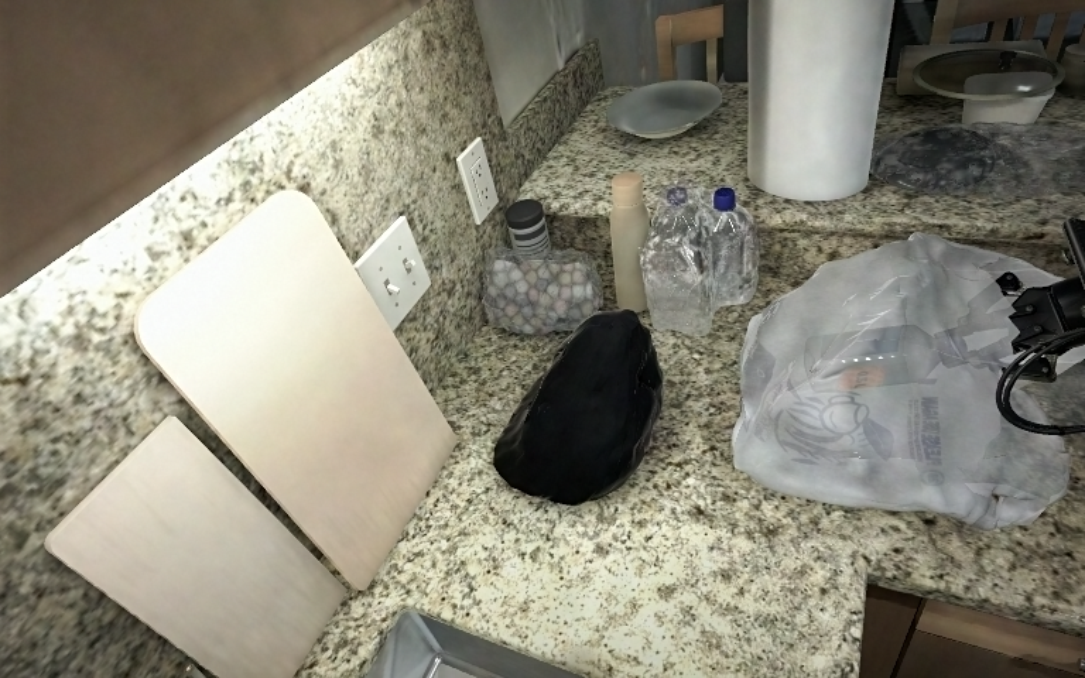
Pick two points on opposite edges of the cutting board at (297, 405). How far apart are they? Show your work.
Physical span ≈ 23.3 cm
Edges: (238, 458), (388, 325)
Span in pixels = √((388 - 238)² + (458 - 325)²) = 200 px
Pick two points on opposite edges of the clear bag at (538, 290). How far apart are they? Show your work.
Physical span ≈ 18.8 cm
Edges: (484, 290), (603, 290)
Span in pixels = 603 - 484 = 119 px
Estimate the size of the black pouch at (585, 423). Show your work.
Physical span ≈ 24.7 cm
Edges: (534, 497), (650, 333)
Span in pixels = √((650 - 534)² + (497 - 333)²) = 201 px
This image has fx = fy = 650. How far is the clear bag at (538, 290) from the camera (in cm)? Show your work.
Depth = focal length · physical span / span in pixels = 650 · 18.8 / 119 = 102.7 cm
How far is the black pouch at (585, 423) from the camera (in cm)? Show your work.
Depth = focal length · physical span / span in pixels = 650 · 24.7 / 201 = 79.9 cm
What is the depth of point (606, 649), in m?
0.669
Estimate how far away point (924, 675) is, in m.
0.839
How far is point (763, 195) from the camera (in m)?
1.011
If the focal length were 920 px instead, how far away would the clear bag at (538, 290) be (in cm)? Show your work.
Depth = focal length · physical span / span in pixels = 920 · 18.8 / 119 = 145.3 cm
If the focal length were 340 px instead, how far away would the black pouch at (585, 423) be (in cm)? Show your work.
Depth = focal length · physical span / span in pixels = 340 · 24.7 / 201 = 41.8 cm
